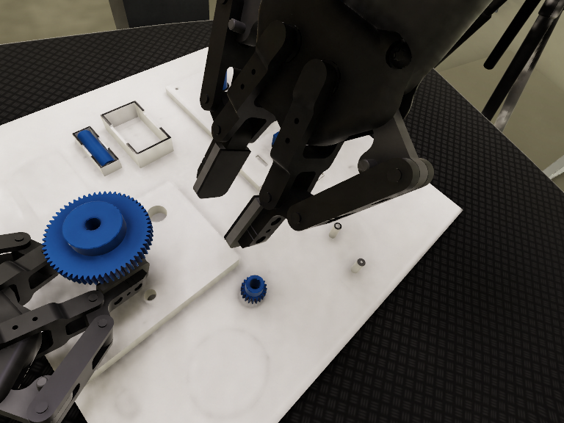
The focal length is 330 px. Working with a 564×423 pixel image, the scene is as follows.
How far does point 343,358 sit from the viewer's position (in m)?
0.276

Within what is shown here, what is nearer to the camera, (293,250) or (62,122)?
(293,250)

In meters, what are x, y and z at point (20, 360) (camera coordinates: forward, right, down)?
(0.173, -0.138, 0.078)

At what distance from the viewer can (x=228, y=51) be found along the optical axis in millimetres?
166

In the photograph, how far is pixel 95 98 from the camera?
374 mm

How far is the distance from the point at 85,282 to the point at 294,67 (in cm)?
17.2

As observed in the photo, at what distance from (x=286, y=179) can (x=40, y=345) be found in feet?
0.576

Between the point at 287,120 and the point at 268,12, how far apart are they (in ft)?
0.165

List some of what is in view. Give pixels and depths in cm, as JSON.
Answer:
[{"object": "large blue gear", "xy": [93, 222], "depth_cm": 20.5}, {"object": "light stand", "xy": [532, 50], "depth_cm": 52.1}, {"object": "blue rod", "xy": [85, 138], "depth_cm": 32.7}, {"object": "small blue gear", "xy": [246, 288], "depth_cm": 26.8}]

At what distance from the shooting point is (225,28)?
0.527 ft

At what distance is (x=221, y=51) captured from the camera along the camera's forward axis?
164 millimetres

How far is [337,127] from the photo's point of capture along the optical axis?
129 mm

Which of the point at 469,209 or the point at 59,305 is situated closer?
the point at 59,305

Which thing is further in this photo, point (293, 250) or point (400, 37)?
point (293, 250)

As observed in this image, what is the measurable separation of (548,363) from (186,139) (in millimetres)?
416

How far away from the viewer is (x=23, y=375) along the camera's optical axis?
18.0 centimetres

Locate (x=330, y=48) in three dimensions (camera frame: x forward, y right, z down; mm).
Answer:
(126, 19, -63)

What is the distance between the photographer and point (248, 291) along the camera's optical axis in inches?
10.52
